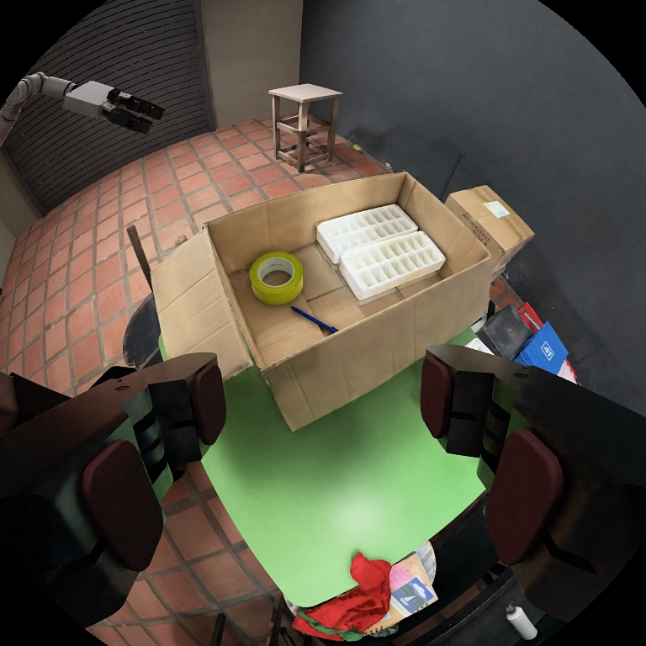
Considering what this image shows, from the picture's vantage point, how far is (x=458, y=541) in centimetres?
71.8

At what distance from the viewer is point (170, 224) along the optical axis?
158.8 cm

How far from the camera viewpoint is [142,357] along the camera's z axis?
0.527 metres

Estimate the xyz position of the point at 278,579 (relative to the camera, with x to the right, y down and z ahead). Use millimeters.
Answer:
(-79, 460, 318)

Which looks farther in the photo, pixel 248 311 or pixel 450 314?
pixel 248 311

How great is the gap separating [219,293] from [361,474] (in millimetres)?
390

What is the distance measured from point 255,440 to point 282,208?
0.448 meters

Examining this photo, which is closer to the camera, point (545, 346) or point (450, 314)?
point (450, 314)

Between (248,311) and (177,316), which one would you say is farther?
(248,311)

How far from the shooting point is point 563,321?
1254 mm

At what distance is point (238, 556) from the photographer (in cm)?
79.9

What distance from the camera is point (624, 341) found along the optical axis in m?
0.841

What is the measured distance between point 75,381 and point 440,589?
2082mm

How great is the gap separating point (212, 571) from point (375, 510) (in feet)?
3.348

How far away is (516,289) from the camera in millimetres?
1532

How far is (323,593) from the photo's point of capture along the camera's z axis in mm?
308

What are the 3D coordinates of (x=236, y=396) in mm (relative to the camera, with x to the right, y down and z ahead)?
(-162, 138, 472)
